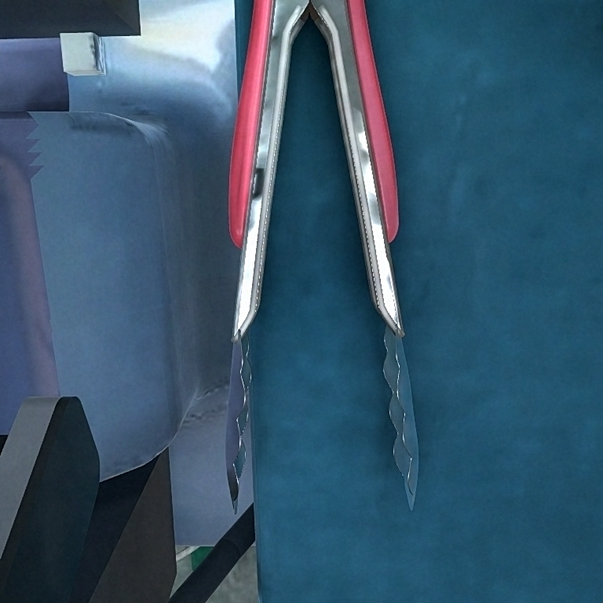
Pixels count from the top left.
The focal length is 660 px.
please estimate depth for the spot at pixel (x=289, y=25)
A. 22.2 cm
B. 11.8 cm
A
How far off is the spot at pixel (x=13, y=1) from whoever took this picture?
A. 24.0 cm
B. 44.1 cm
B
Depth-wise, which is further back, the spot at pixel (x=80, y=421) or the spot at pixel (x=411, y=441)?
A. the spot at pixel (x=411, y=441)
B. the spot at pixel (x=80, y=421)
A
